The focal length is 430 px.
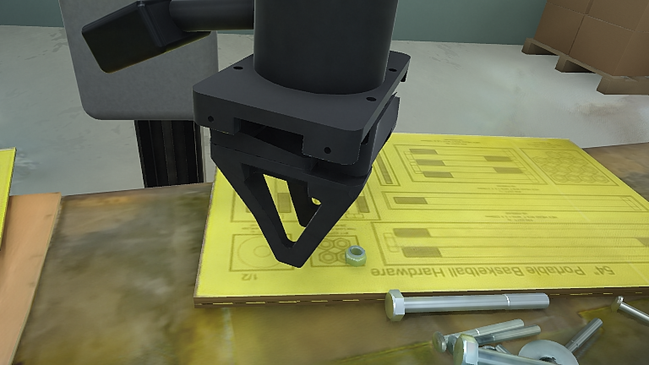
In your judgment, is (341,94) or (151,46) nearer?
(341,94)

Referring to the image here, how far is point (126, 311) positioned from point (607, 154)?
0.51 meters

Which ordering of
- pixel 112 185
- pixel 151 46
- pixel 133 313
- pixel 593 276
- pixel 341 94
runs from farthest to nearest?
pixel 112 185, pixel 593 276, pixel 133 313, pixel 151 46, pixel 341 94

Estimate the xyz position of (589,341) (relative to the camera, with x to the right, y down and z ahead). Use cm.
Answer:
(16.0, 9.6, 26.1)

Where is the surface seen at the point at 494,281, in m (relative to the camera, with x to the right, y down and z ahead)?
(0.111, 0.065, 0.282)

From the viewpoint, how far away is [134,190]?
34.3 cm

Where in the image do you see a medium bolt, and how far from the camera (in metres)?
(483, 302), 0.266 metres

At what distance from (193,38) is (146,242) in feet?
0.51

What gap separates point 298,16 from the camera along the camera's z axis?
5.91 inches

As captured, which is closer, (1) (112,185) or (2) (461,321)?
(2) (461,321)

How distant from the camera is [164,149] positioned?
723mm

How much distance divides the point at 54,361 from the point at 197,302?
2.89 inches

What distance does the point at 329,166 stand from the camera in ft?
0.56

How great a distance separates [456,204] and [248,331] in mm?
198

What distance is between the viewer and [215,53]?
537 mm

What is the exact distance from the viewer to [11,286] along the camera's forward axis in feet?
0.82

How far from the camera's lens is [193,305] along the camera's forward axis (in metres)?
0.26

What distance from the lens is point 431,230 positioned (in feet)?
1.05
